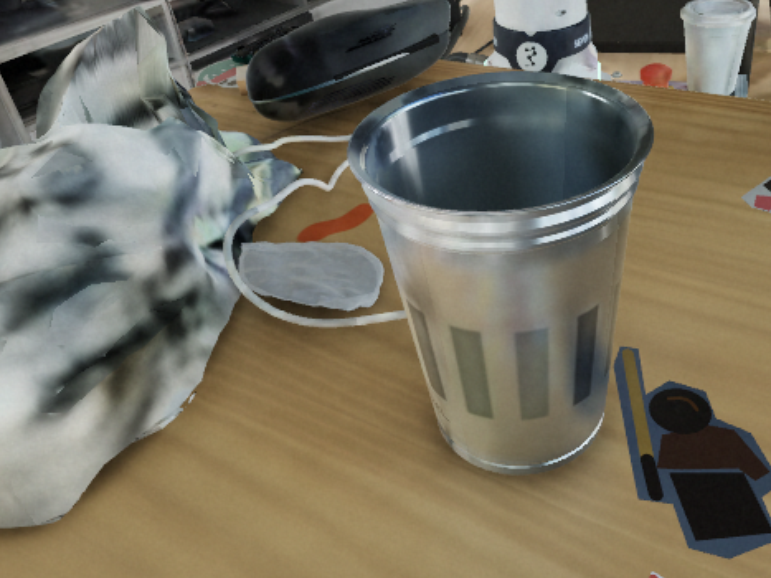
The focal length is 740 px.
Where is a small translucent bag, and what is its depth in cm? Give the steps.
Location: (274, 266)
Endpoints: (239, 265), (382, 280)
Size in the image = sqrt((382 - 239)**2 + (280 - 265)**2) = 144 px
Actual size ~ 7.2 cm
Depth = focal length * actual size / size in the image = 740 * 7.2 / 144 = 37.0 cm
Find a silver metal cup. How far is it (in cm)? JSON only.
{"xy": [492, 307], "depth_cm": 21.4}
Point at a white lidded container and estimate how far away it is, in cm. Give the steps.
Location: (712, 55)
Endpoints: (685, 40), (744, 47)
Size in the image = sqrt((744 - 685)**2 + (47 - 40)**2) = 59 px
Actual size ~ 7.4 cm
Depth = focal length * actual size / size in the image = 740 * 7.4 / 59 = 92.8 cm
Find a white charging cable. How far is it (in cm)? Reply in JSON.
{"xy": [359, 321], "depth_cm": 32.3}
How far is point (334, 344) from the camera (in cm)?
33.6
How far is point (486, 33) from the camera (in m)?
1.398
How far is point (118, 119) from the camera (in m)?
0.406
